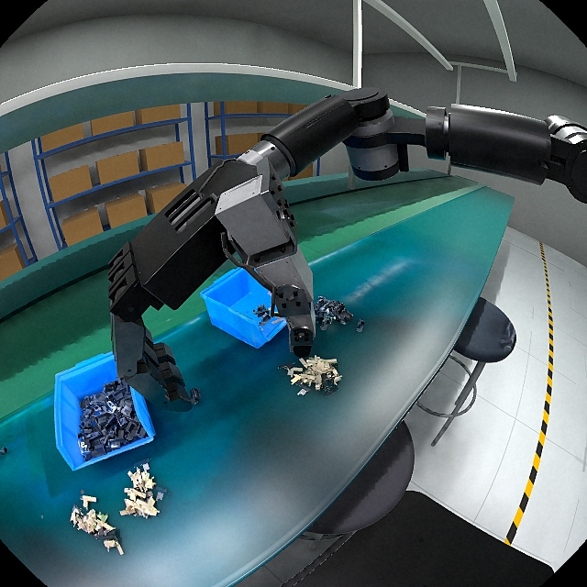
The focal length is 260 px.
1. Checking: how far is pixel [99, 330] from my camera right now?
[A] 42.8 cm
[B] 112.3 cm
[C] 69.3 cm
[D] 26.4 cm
A
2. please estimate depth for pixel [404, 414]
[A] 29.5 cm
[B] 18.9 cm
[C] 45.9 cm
A
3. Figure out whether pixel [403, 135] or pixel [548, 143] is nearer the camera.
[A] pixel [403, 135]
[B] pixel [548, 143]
B
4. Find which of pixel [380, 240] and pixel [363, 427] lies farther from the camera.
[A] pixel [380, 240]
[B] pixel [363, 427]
A
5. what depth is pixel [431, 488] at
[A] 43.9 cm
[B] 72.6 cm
B
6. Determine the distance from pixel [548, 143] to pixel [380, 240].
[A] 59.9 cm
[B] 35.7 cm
A
